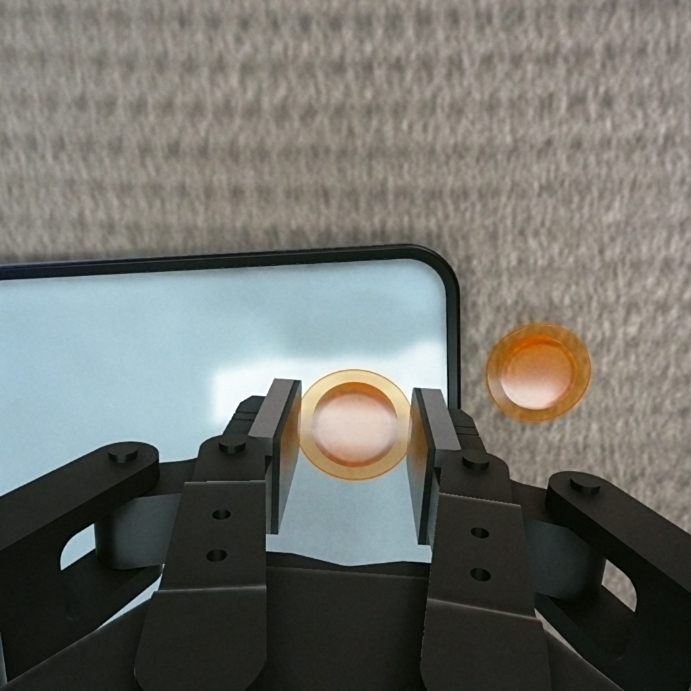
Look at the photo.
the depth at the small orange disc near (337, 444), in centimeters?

About 15.4cm.

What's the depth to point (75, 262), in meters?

Approximately 0.173m.

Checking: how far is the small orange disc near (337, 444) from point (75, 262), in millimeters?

About 91mm.

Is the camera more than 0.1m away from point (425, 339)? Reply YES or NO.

YES.

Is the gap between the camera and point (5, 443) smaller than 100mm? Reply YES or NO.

NO.

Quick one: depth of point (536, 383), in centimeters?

17.7cm from the camera.

